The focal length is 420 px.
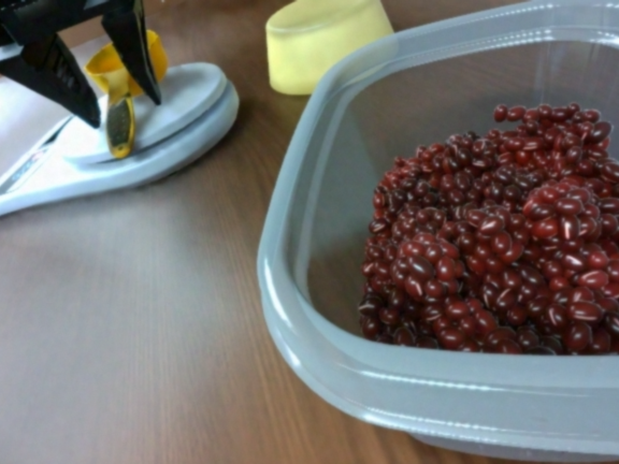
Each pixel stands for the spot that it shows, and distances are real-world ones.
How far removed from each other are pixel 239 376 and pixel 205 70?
26.9cm

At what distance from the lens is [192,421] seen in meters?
0.16

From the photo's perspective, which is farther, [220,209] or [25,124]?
[25,124]

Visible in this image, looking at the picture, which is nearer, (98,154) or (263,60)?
(98,154)

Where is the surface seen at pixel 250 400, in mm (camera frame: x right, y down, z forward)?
(-22, 64, 158)

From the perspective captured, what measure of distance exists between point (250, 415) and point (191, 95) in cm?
24.2

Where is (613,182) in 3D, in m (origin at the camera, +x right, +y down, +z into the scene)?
(0.100, -0.017, 0.141)

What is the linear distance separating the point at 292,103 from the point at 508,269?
0.26 m

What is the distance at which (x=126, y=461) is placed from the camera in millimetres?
154

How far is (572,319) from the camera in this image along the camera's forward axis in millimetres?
103

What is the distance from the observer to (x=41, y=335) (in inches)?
8.63

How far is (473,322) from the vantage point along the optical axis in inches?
4.44

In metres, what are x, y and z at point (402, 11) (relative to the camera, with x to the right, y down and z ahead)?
(0.094, -0.225, 0.428)

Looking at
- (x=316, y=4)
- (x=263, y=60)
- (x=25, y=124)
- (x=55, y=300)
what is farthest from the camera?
(x=25, y=124)

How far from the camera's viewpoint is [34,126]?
1.662 ft

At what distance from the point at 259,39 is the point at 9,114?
0.38 metres

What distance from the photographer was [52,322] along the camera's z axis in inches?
8.83

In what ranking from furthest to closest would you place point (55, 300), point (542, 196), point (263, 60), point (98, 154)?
point (263, 60), point (98, 154), point (55, 300), point (542, 196)

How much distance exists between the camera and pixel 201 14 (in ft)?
2.31

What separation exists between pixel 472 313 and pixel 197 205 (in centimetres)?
19.6

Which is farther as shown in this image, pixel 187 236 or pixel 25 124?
pixel 25 124

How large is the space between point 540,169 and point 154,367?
18.1 centimetres

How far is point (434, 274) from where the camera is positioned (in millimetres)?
118
